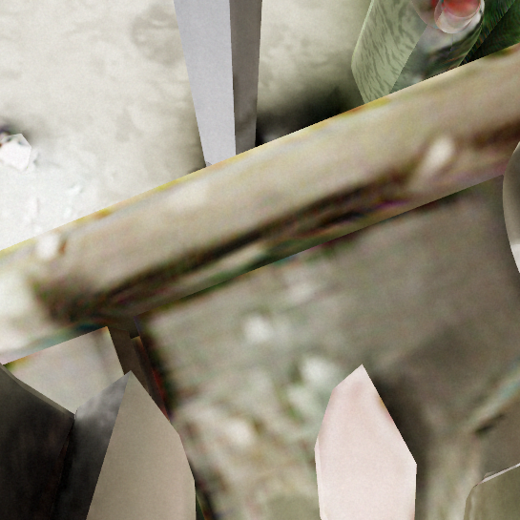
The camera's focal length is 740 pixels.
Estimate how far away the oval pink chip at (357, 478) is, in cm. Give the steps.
Actual size ≈ 1.3 cm
Endpoints: (317, 482), (415, 473)
Apparent size = √((415 - 317)² + (482 - 473)²) = 98 px
Depth = focal length · actual size / apparent size = 740 · 1.3 / 98 = 9.8 cm
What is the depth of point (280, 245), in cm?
13.0
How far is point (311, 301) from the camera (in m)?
0.109
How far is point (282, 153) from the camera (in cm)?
13.2
